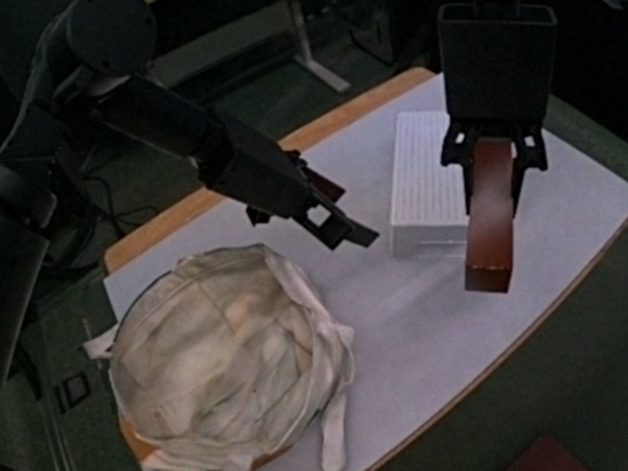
Operator: how far the cream cloth bag located at (237, 339) from the spot at pixel (180, 230)
A. 44 centimeters
B. 77 centimeters
C. 15 centimeters
D. 26 centimeters
Robot: D
Operator: The spot at pixel (46, 275) — depth?
A. 334 centimeters
B. 71 centimeters
C. 154 centimeters
Robot: C
Operator: Looking at this photo, what's the depth of the spot at pixel (180, 230)?
A. 148 centimeters
B. 76 centimeters
Robot: B
Operator: nearer the camera? the spot at pixel (488, 55) or the spot at pixel (393, 322)
A. the spot at pixel (393, 322)
B. the spot at pixel (488, 55)
Robot: B
Operator: What is the direct line distance between the spot at pixel (453, 127) and the spot at pixel (530, 285)?
A. 14 centimeters
B. 3 centimeters
C. 7 centimeters
D. 29 centimeters
Robot: D
Operator: How far from the camera would you say the cream cloth bag located at (237, 339) is?
A. 59 centimeters
B. 34 centimeters
Robot: A
Operator: Between the spot at pixel (453, 127) and the spot at pixel (171, 405), which is nearer the lens?
A. the spot at pixel (171, 405)
B. the spot at pixel (453, 127)
Robot: B
Operator: What distance separates the spot at pixel (530, 285) from the camera?
A. 260 centimeters
B. 120 centimeters
C. 562 centimeters
D. 55 centimeters
Robot: D
